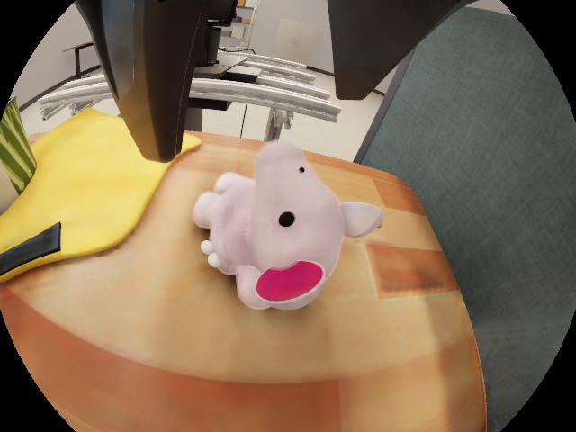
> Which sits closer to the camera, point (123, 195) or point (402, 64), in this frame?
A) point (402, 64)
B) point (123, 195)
B
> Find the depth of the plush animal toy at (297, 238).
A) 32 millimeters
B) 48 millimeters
B
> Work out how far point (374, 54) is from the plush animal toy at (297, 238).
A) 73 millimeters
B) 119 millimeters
A
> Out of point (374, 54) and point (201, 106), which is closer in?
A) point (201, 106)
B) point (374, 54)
B
